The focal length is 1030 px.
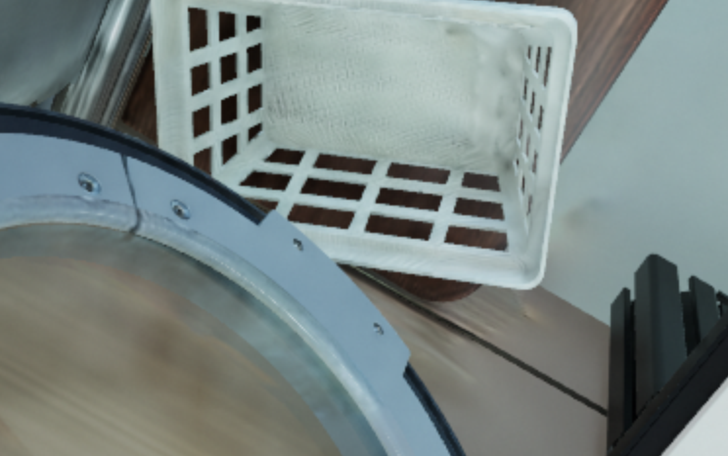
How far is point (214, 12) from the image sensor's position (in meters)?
0.384

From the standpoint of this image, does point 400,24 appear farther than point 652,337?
No

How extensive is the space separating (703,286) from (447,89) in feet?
0.607

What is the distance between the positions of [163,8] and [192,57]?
0.072 ft

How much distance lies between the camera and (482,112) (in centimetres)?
41.1

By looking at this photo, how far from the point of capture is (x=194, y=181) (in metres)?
0.326

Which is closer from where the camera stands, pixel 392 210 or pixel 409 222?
pixel 392 210

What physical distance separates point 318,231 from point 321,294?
59mm

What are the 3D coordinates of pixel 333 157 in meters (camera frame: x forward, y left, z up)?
(0.436, 0.013, 0.030)

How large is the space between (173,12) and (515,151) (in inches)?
5.61

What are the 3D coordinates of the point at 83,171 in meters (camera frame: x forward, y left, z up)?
(0.282, 0.076, 0.015)

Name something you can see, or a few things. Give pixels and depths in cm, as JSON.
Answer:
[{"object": "white basket", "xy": [331, 102], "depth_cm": 42.4}]

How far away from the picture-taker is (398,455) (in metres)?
0.314

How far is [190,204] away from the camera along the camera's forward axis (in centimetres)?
31.0

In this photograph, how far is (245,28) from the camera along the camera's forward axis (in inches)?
15.96

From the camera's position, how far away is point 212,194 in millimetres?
328

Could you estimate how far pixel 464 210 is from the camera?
1.416 ft

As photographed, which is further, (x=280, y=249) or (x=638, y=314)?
(x=638, y=314)
